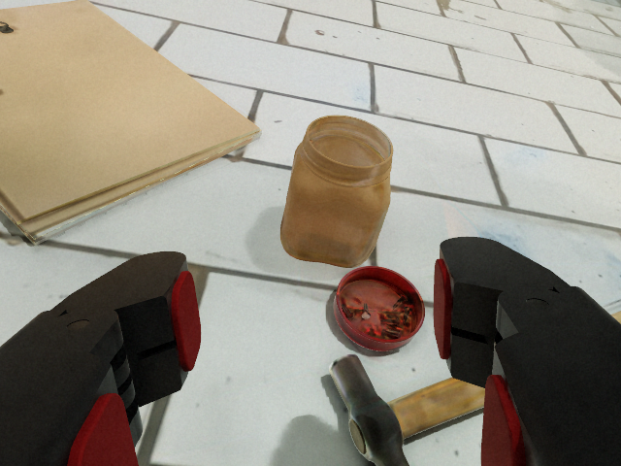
The camera sees point (255, 169) at a depth of 40 centimetres.
Going straight from the orange-brown jar near (326, 215) to point (80, 165) covers 20 centimetres.
Relative to the red jar lid near (369, 287), the tan board near (74, 126) is further back by 6 centimetres.
The range from the camera to the hammer near (386, 421) is 24 centimetres.
Measured from the camera, the orange-brown jar near (326, 215) is 29 centimetres away.
